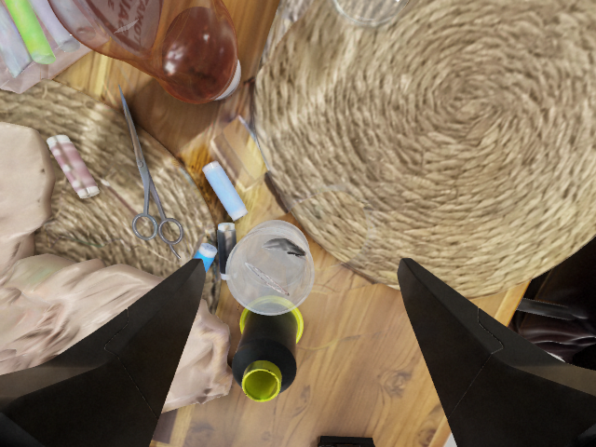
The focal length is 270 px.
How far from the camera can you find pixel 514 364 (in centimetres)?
6.4

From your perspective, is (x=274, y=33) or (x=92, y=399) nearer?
(x=92, y=399)

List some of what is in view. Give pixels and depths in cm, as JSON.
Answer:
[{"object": "pink thread spool", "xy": [67, 162], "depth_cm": 22.8}, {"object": "long silver scissors", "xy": [148, 185], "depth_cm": 24.3}, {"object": "clear plastic container", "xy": [275, 267], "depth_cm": 23.6}, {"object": "light blue thread spool", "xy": [230, 205], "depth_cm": 23.9}, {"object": "black thread cone", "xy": [274, 358], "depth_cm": 20.4}]

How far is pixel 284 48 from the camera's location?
226 mm

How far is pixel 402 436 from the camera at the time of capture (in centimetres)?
30.3

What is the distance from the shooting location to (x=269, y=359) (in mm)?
203

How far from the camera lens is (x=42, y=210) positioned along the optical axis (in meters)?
0.236

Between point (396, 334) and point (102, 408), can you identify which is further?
point (396, 334)

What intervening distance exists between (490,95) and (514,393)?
10.05 inches

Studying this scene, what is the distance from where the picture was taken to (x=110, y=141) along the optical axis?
240 mm

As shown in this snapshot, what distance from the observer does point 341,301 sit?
27.3 centimetres

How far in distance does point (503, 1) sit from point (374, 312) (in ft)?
0.962

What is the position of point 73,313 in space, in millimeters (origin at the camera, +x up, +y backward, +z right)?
(-76, -226, -191)

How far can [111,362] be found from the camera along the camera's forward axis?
0.218ft

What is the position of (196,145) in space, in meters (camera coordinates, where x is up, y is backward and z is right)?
(0.072, -0.246, -0.094)

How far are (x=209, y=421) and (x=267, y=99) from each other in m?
0.346

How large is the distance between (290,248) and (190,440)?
274 millimetres

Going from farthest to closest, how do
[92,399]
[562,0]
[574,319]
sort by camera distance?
[574,319] → [562,0] → [92,399]
